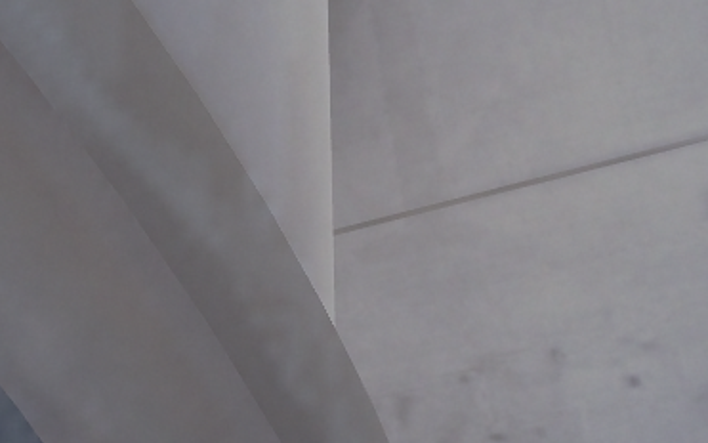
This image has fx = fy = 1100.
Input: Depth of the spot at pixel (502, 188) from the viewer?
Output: around 29.8 centimetres
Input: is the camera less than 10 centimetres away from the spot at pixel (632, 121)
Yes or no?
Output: no
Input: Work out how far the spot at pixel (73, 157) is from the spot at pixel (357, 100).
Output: around 25.3 centimetres
